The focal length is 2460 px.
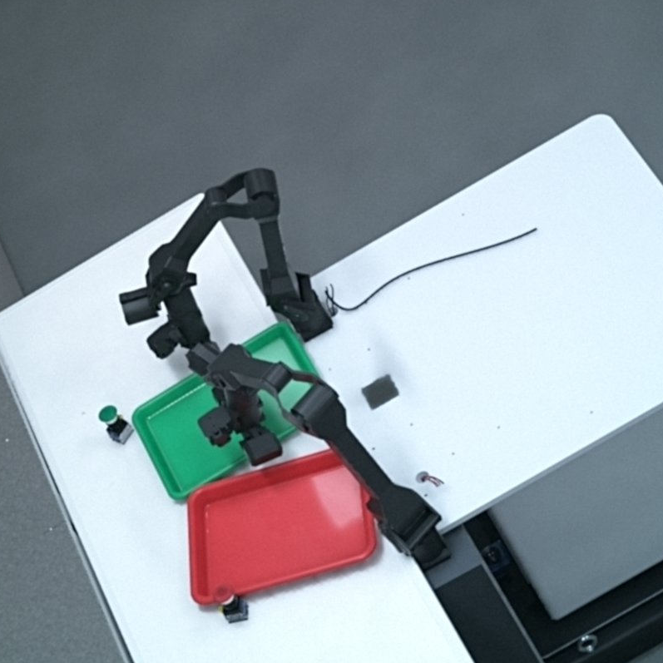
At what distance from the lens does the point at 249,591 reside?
4.224 m

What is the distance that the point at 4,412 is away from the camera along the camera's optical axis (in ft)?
15.136

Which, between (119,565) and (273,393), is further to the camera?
(119,565)

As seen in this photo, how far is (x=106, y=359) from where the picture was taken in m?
4.736

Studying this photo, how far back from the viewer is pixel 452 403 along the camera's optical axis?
14.345 feet

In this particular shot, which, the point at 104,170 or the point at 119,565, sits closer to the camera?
the point at 119,565

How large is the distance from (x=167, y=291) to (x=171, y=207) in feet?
5.404

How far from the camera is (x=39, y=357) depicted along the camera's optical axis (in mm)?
4807

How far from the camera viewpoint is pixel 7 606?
4.319 m

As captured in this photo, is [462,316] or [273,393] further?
[462,316]

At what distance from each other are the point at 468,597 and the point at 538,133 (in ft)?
5.887

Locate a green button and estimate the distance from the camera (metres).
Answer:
(121, 428), 4.564 metres

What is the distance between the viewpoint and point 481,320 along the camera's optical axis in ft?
14.650

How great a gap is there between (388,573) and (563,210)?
2.656 feet

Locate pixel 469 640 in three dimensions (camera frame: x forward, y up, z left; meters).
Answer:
(4.303, -0.538, -0.241)

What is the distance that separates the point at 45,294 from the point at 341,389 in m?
0.749

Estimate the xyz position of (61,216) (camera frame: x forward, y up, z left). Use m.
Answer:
(6.176, 0.288, 0.679)

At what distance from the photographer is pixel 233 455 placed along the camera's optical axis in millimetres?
4463

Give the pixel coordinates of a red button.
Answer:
(228,608)
